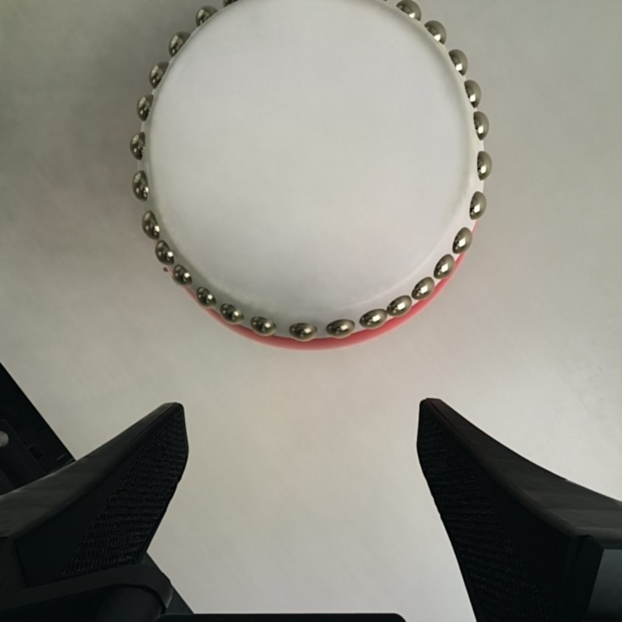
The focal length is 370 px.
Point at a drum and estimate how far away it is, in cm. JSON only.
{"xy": [358, 209], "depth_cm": 11.9}
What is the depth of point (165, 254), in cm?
12.5
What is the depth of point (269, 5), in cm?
11.7
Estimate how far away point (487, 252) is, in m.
0.221
